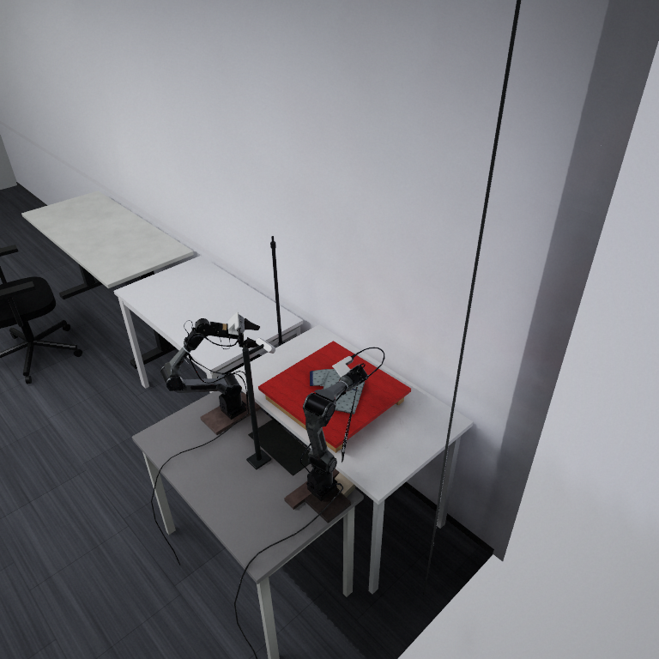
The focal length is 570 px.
Question: In terms of distance from the camera, does pixel column 331, row 305 exceed pixel column 220, row 515?
Answer: Yes.

Question: In terms of distance from the camera, does pixel column 312, row 45 exceed pixel column 402, row 595?
Answer: No.

Question: In terms of distance from the camera, does pixel column 269, row 318 exceed pixel column 143, row 397?
Answer: No.

Question: Pixel column 294, row 430 is how far from the camera? [feet] Digits only.
Answer: 8.1

Question: how far between pixel column 143, row 397 and pixel column 331, row 305
[feet] Digits only.
Answer: 5.1

